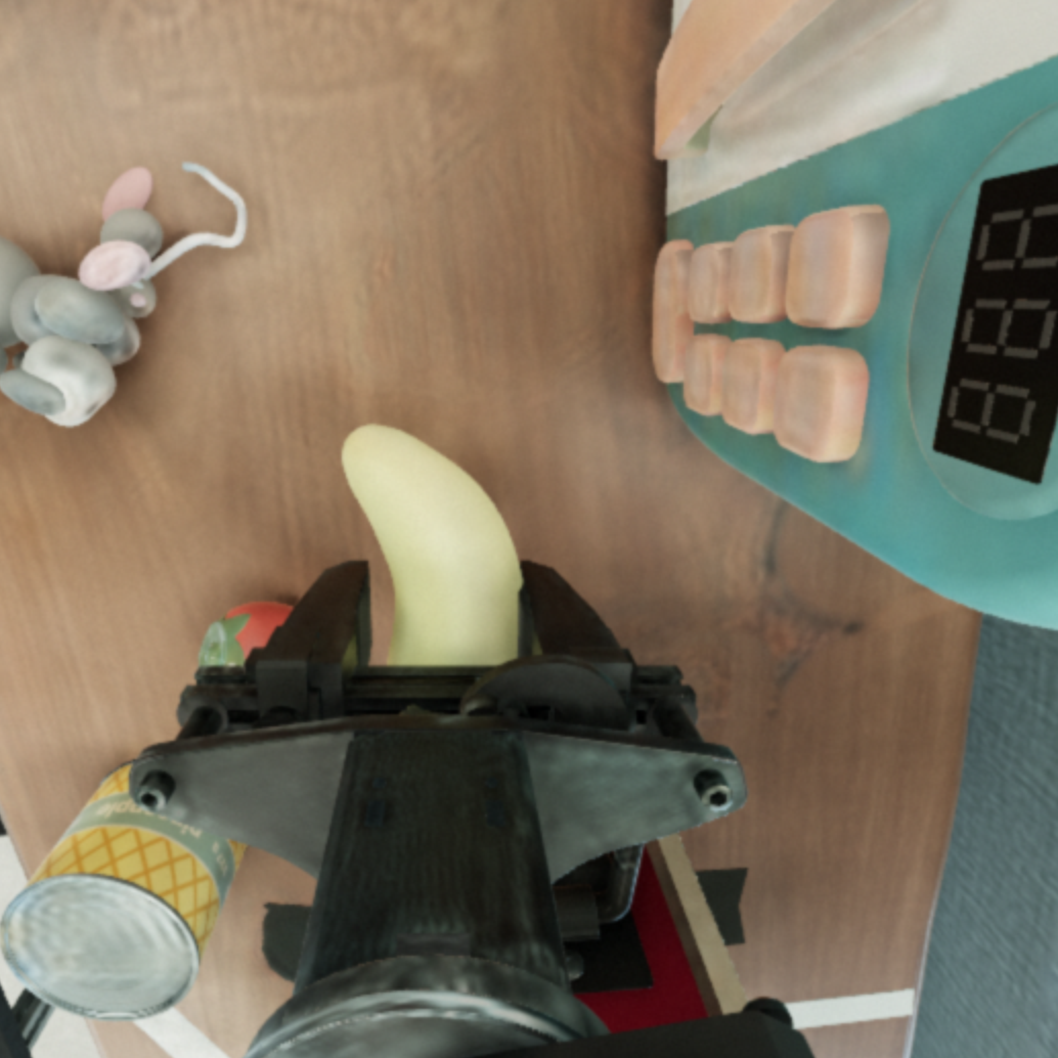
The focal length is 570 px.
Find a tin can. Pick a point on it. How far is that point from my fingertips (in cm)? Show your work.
Where the fingertips would meet: at (440, 597), depth: about 15.7 cm
Tin can: at (105, 897), depth: about 18.5 cm
Ahead = object depth - fingertip depth = 18.5 - 15.7 = 2.8 cm
Right of the fingertips: about -10.8 cm
Down from the fingertips: about 10.3 cm
Total distance = sqrt(ahead^2 + right^2 + down^2) = sqrt(2.8^2 + (-10.8)^2 + 10.3^2) = 15.2 cm
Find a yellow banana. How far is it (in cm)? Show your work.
Position in the image: (465, 543)
Edges: (385, 555), (507, 528)
Span in the image = sqrt((507 - 385)^2 + (555 - 528)^2) = 125 px
True span: about 2.9 cm
Distance = focal length * true span / span in the image = 570 * 2.9 / 125 = 13.2 cm
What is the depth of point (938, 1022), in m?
0.257
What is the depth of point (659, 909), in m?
0.193
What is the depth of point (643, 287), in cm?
17.7
